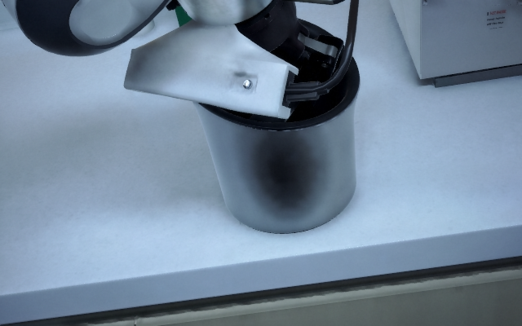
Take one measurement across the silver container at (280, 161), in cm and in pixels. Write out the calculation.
Physical span ≈ 14.0 cm
Edges: (216, 171), (355, 151)
Span in pixels = √((355 − 216)² + (171 − 151)²) = 140 px
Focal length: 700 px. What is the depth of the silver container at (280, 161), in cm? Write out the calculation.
Distance from the camera = focal length × physical span ÷ span in pixels = 700 × 14.0 ÷ 140 = 70.0 cm
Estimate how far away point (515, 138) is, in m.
0.77
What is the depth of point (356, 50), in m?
0.96
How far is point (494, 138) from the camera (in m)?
0.77
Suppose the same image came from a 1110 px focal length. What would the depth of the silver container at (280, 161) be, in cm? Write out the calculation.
Distance from the camera = focal length × physical span ÷ span in pixels = 1110 × 14.0 ÷ 140 = 111.0 cm
